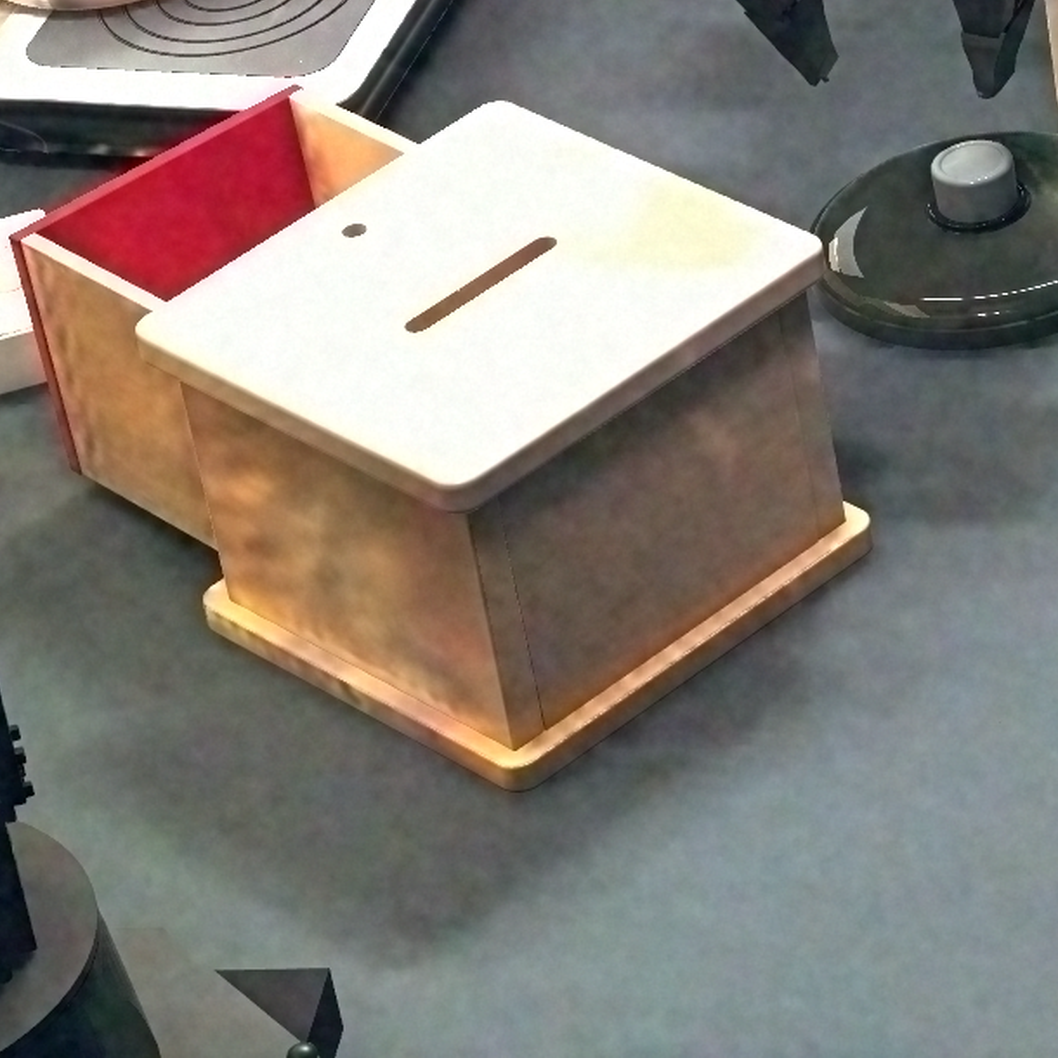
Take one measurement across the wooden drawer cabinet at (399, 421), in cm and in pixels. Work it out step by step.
Physical size: about 18.4 cm
Opposite edges: (216, 551), (721, 195)
Size in pixels = sqrt((721 - 216)^2 + (551 - 195)^2) = 618 px
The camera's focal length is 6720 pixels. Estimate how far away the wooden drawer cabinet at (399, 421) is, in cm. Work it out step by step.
Depth = focal length * physical size / size in pixels = 6720 * 18.4 / 618 = 200.1 cm
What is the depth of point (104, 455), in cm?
206.3
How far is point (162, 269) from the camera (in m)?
2.078
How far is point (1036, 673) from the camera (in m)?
1.935
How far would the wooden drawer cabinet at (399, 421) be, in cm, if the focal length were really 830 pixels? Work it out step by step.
Depth = focal length * physical size / size in pixels = 830 * 18.4 / 618 = 24.7 cm
